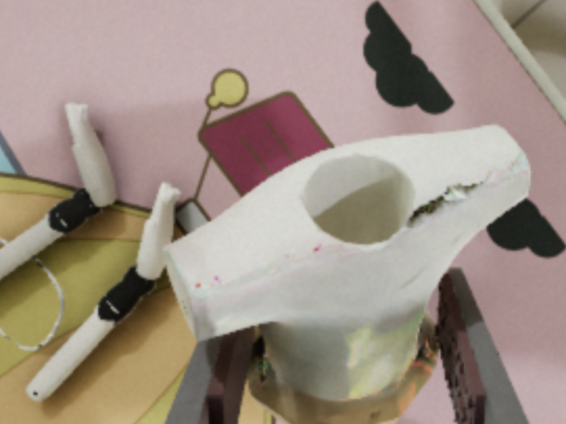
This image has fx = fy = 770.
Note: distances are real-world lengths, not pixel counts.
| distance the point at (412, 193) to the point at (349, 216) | 1.0 inches |
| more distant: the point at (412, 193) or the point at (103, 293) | The point at (103, 293) |
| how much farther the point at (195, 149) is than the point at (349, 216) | 3.7 inches |
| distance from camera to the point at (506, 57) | 9.7 inches |
